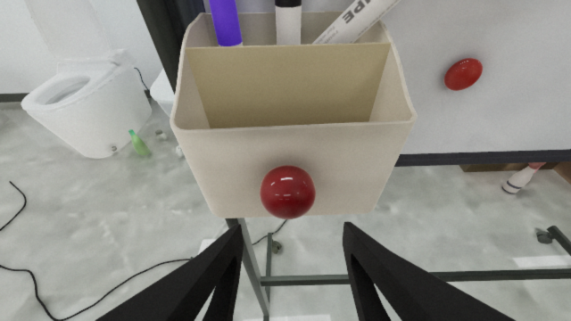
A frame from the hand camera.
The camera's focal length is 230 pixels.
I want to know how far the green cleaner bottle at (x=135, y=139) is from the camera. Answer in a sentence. I'd estimate 57.0 inches.
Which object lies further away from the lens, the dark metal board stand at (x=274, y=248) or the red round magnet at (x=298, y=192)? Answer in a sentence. The dark metal board stand sits farther back.
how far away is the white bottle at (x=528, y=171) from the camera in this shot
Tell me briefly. Roughly 44.1 inches from the viewpoint.
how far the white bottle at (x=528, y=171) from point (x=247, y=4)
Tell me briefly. 62.0 inches or so.
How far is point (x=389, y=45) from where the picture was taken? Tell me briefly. Around 4.9 inches.
